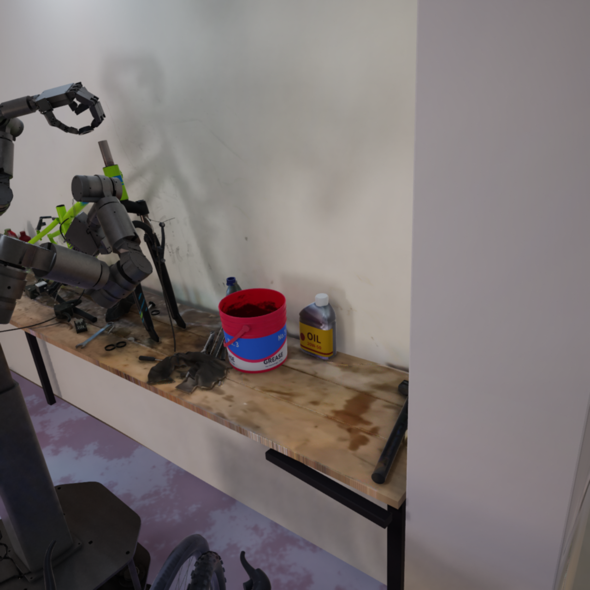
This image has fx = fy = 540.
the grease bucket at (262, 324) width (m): 0.18
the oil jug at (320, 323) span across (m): 0.12
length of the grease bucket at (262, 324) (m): 0.27
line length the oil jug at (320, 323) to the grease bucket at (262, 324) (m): 0.18
